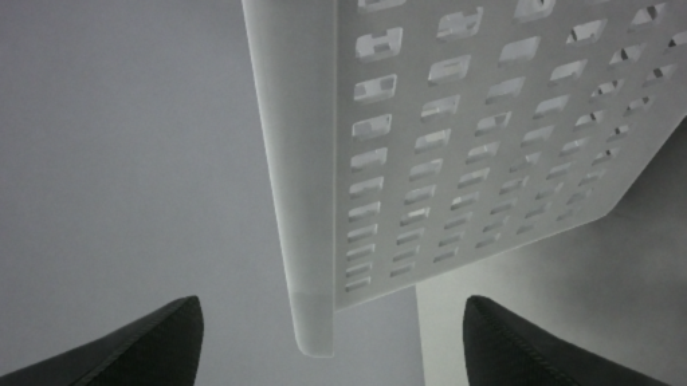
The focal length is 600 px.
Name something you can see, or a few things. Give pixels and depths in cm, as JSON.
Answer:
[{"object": "white plastic basket", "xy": [314, 186], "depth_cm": 9.7}]

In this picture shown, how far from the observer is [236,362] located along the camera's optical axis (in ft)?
1.916

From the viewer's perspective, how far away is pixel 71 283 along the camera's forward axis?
22.75 inches

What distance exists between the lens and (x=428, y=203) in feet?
0.469

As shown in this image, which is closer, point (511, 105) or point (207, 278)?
point (511, 105)

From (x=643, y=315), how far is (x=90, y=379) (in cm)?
17.6

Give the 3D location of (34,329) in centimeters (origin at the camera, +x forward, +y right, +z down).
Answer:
(57.3, -29.7, 13.1)

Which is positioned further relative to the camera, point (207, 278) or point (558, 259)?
point (207, 278)

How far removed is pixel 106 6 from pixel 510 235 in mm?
543

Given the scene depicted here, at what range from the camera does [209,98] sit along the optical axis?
598mm

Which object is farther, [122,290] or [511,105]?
[122,290]

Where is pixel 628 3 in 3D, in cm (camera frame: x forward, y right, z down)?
(10.6, 5.1, -3.4)

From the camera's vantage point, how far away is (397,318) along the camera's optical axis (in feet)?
1.960

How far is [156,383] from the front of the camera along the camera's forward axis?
103 millimetres

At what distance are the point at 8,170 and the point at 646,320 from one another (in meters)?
0.577

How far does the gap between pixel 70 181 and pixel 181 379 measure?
52.3cm

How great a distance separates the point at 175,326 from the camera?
112mm

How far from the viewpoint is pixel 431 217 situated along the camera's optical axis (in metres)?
0.150
